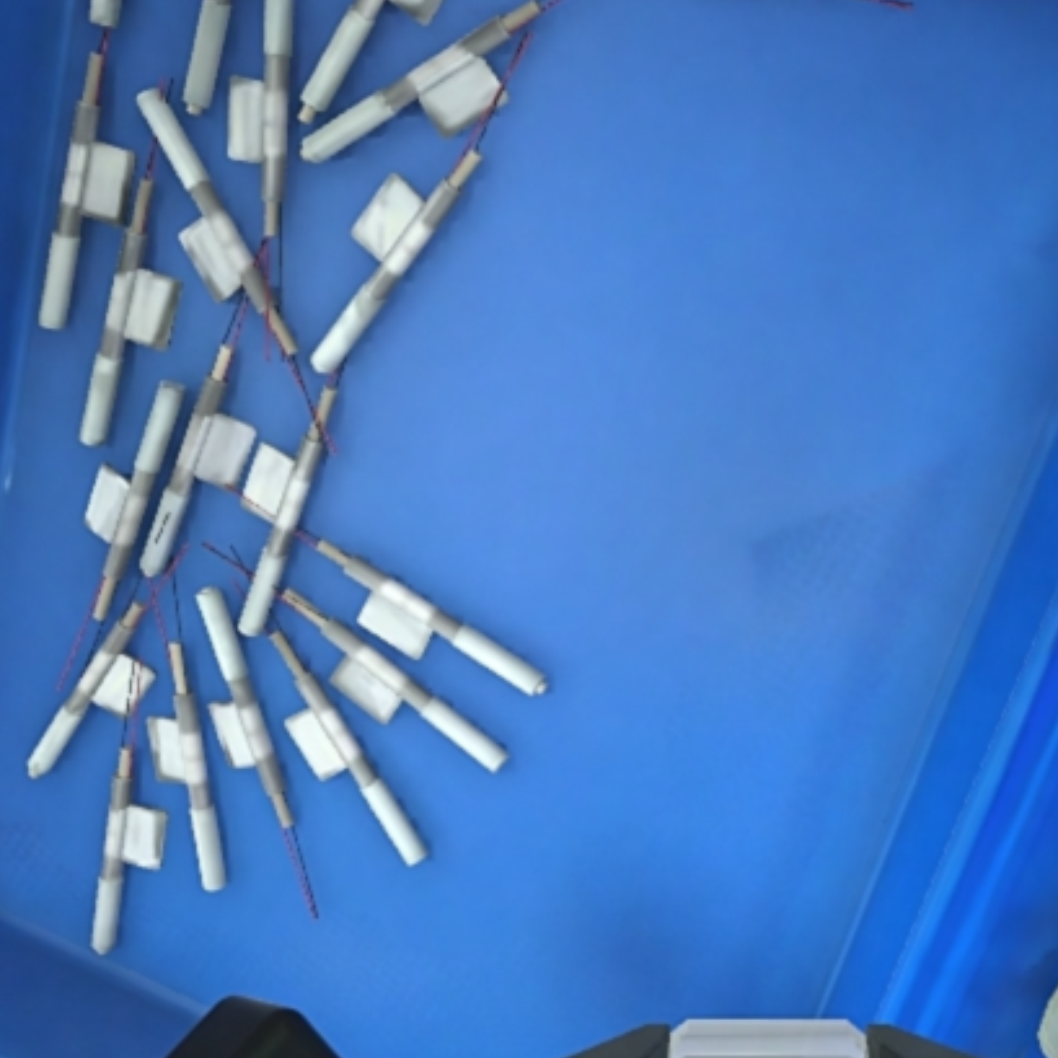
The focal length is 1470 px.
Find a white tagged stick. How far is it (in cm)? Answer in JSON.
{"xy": [213, 441], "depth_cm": 31.0}
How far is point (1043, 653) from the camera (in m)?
0.244
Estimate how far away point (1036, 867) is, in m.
0.259
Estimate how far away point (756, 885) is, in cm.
30.9
